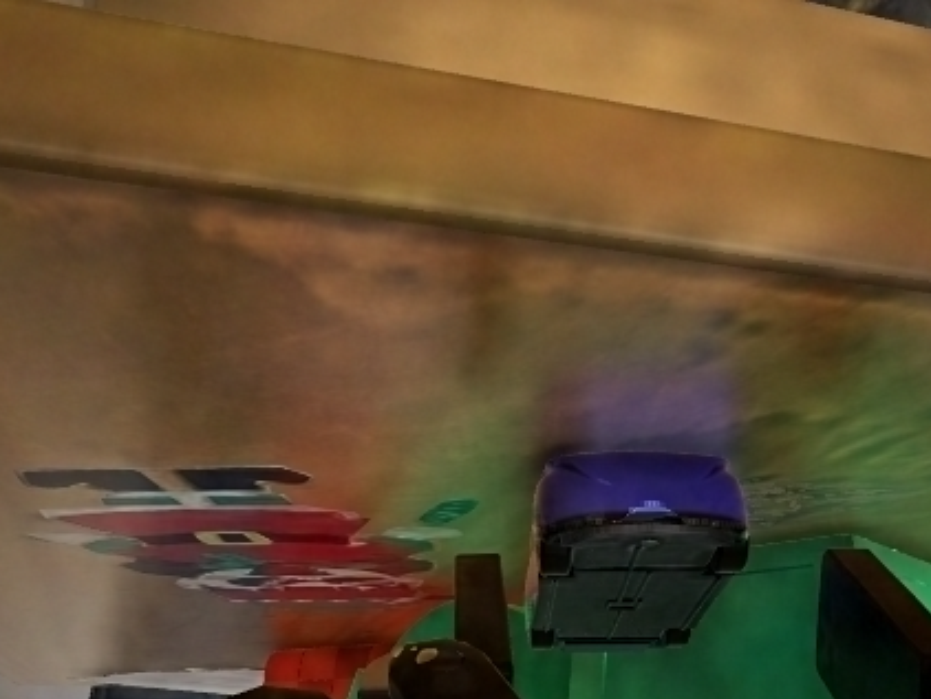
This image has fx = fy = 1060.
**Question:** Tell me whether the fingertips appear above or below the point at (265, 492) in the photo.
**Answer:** Below

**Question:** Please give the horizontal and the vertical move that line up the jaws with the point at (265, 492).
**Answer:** Left by 6.6 centimeters and up by 1.2 centimeters

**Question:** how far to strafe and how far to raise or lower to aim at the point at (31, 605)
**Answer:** Left by 15.9 centimeters and down by 6.2 centimeters

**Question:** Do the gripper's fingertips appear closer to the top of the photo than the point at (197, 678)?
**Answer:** Yes

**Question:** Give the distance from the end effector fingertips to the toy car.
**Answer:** Roughly 0.8 centimeters

